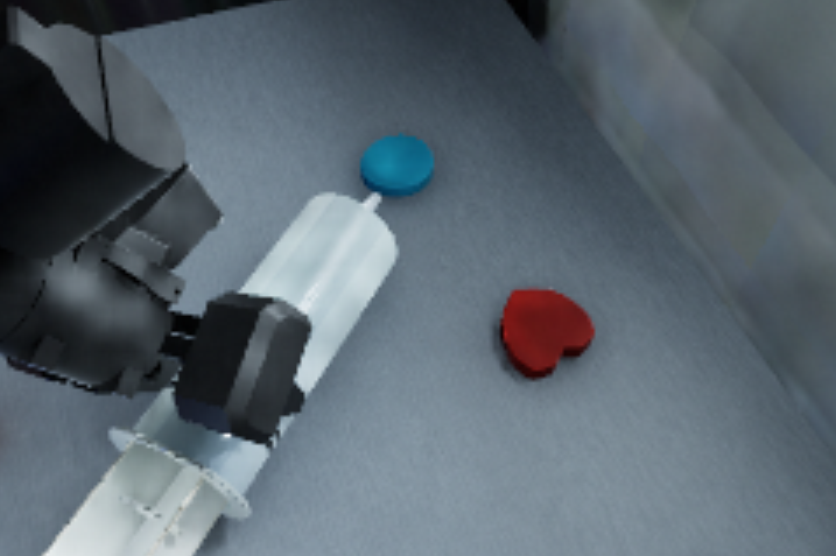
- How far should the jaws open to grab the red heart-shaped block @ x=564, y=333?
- Maybe 60 mm.
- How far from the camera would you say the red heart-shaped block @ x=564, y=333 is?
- Approximately 470 mm.
